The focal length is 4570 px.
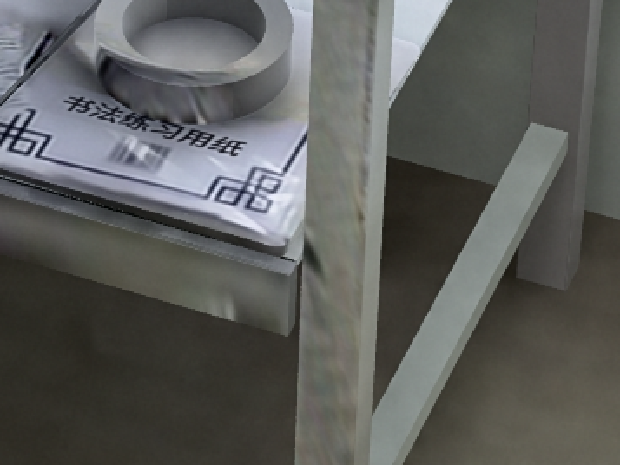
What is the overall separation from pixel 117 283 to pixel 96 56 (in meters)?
0.15

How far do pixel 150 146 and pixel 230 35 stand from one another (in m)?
0.12

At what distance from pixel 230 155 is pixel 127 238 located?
83mm

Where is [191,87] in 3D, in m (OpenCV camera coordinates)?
(-0.072, -0.089, 2.801)

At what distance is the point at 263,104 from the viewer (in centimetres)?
283.3

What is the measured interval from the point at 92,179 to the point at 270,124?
0.398 feet

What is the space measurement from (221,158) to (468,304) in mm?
362

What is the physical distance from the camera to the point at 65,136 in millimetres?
2811

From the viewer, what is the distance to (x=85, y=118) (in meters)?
2.83

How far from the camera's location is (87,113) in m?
2.83

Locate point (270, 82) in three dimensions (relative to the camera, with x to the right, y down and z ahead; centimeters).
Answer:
(-2.5, -9.3, 282.8)

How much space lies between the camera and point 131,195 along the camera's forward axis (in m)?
2.77

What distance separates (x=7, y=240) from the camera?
281.9 cm

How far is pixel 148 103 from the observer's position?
9.242ft

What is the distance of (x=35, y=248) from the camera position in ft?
9.23

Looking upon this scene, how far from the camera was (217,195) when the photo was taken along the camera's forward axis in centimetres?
277.0

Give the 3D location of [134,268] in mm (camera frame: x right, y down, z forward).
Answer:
(-107, 22, 2793)

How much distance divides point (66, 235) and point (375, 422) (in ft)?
1.05
